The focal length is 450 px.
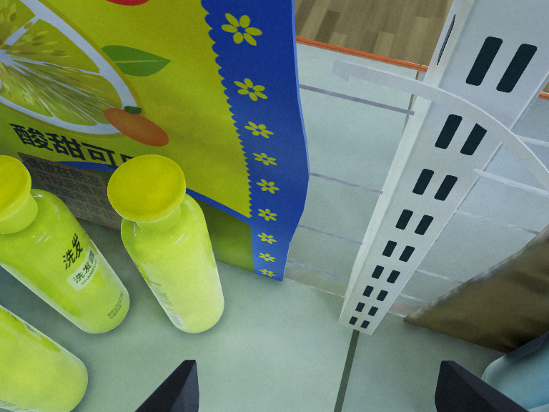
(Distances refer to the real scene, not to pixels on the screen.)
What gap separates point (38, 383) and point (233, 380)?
0.143 metres

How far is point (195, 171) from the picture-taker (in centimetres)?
29.9

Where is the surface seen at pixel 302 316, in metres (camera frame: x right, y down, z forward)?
(0.025, 0.096, 0.391)

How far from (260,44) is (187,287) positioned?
0.597 ft

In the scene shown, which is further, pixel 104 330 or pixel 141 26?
pixel 104 330

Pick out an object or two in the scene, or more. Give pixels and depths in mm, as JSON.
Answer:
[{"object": "yellow bottle", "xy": [24, 253], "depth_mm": 253}]

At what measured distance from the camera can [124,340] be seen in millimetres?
378

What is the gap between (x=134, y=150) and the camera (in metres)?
0.302

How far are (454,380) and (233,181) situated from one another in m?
0.209

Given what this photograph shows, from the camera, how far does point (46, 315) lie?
0.389 metres

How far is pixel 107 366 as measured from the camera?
0.367 meters

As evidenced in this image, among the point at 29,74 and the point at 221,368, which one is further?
the point at 221,368

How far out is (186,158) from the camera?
0.289 meters

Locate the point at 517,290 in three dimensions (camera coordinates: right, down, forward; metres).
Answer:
(0.158, 0.055, 0.291)

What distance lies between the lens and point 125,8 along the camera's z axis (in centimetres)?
16.5

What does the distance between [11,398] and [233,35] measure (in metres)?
0.258

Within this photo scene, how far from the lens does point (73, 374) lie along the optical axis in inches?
12.97

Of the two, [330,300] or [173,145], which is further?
[330,300]
